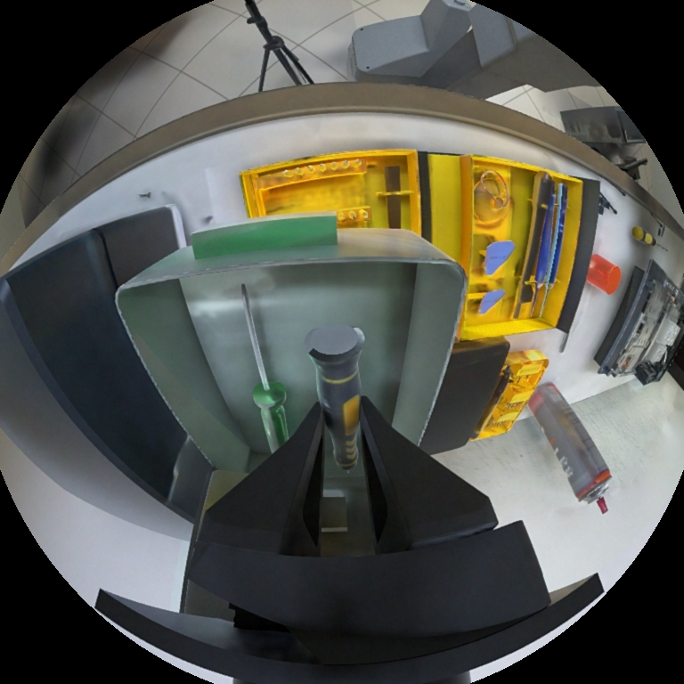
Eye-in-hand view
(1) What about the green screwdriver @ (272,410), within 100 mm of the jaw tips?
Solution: yes
